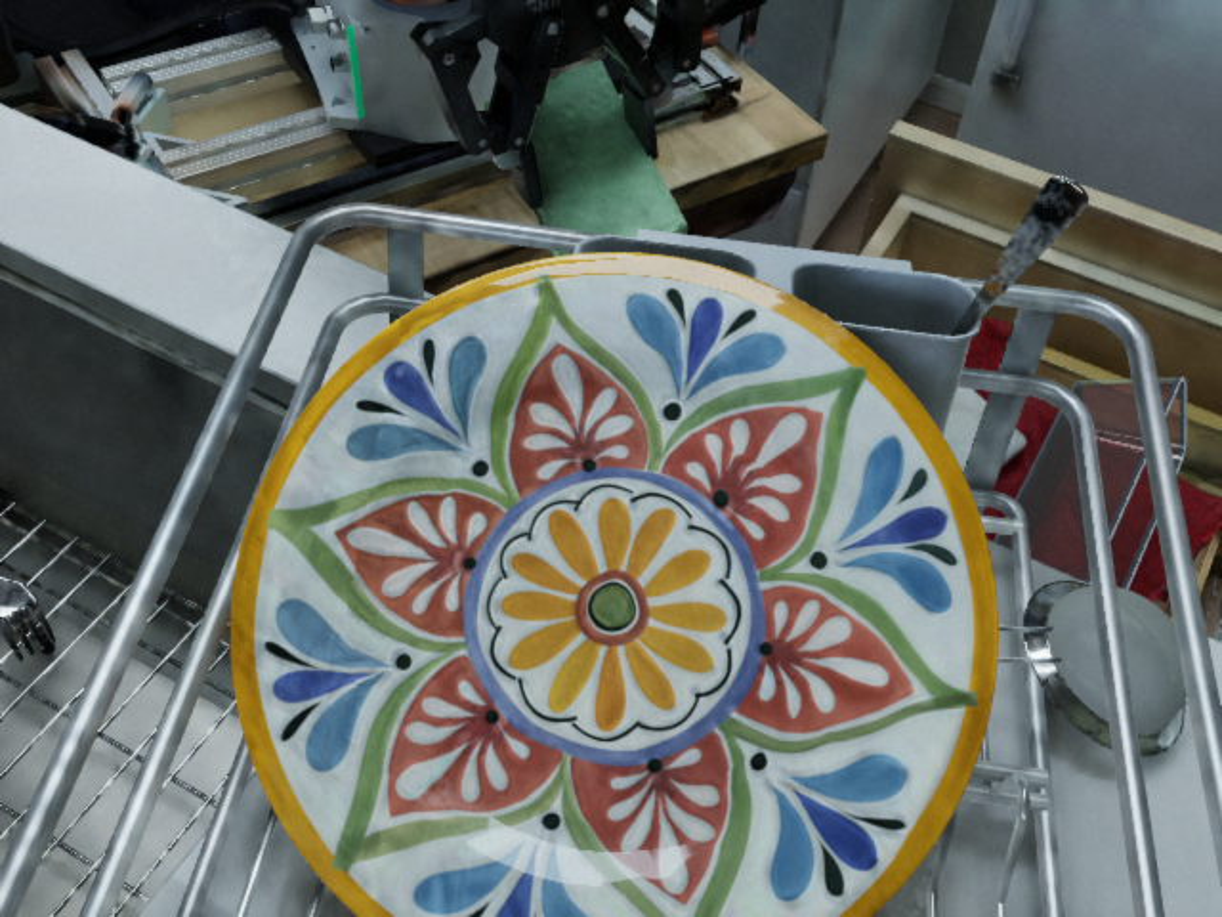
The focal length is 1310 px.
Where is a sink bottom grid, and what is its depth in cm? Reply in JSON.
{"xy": [6, 499], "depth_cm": 85.1}
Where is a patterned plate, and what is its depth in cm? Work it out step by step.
Pixel: (569, 619)
Endpoints: (232, 584), (994, 584)
Size in pixels = 994 − 232 = 762 px
Physical size ≈ 26.4 cm
Distance from the camera = focal length × physical size ÷ size in pixels = 1310 × 26.4 ÷ 762 = 45.4 cm
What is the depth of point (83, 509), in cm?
83.7
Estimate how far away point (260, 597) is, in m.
0.45
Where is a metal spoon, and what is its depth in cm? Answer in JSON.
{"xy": [1035, 226], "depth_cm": 45.6}
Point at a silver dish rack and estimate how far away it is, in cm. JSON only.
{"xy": [96, 703], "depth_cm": 37.9}
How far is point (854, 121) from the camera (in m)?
1.99
